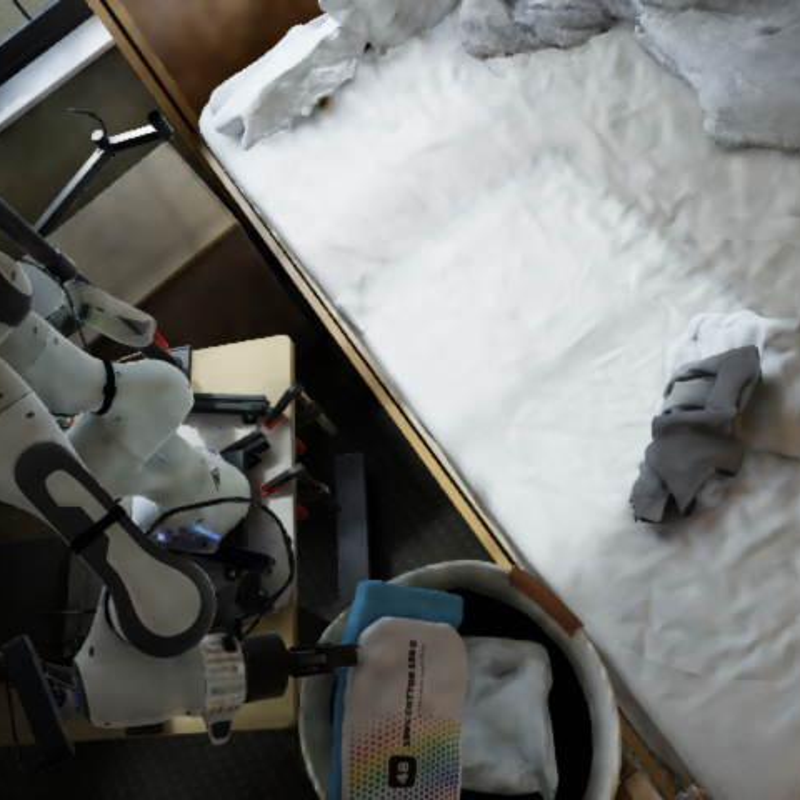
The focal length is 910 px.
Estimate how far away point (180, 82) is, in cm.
234.1
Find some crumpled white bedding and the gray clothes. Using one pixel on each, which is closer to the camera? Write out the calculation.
Crumpled white bedding: at (272, 87), depth: about 202.1 cm
Gray clothes: at (690, 427), depth: about 149.2 cm
Depths: 149.2 < 202.1
Closer to the camera: gray clothes
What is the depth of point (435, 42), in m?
2.063
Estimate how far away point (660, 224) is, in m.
1.745
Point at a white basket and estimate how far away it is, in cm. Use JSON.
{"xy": [515, 594], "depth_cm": 128.2}
